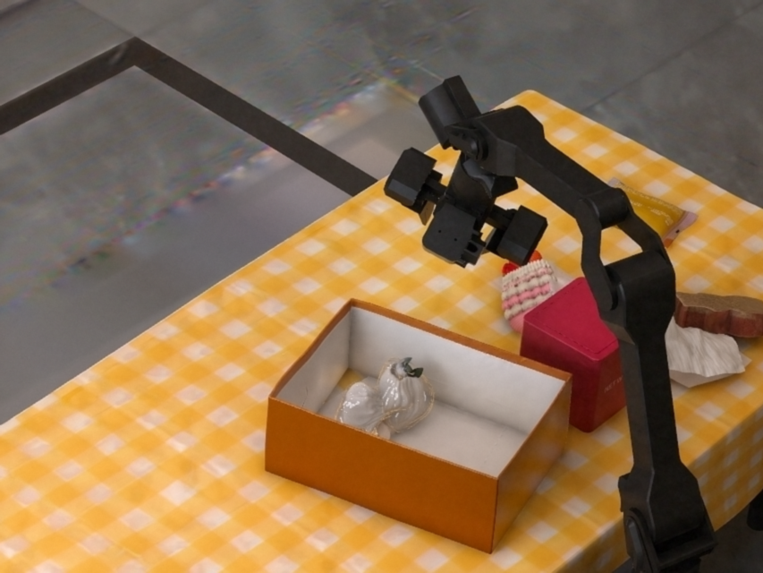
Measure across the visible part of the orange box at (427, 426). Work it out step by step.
Actual size ≈ 32.1 cm
Opposite edges: (284, 374), (549, 470)
Apparent size = √((549 - 284)² + (470 - 374)²) = 282 px
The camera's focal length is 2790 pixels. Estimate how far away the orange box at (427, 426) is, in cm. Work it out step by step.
Depth = focal length · actual size / apparent size = 2790 · 32.1 / 282 = 317.6 cm
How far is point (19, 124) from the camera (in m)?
4.370
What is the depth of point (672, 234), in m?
3.589
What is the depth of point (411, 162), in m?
3.195
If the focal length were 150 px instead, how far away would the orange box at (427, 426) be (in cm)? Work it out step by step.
Depth = focal length · actual size / apparent size = 150 · 32.1 / 282 = 17.1 cm
